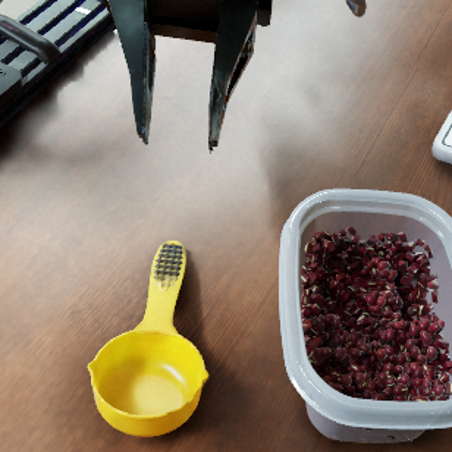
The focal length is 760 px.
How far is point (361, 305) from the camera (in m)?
0.495
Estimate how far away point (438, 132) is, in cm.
65.9
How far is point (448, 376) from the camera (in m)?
0.449
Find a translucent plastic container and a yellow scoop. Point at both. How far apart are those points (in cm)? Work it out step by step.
Translucent plastic container: pixel (420, 219), depth ~ 49.9 cm
Yellow scoop: pixel (135, 372), depth ~ 47.0 cm
Offset in the image plane ~ 20.4 cm
Depth offset = 49.9 - 47.0 = 2.9 cm
Total distance = sqrt(offset in the image plane**2 + depth offset**2) = sqrt(20.4**2 + 2.9**2) = 20.6 cm
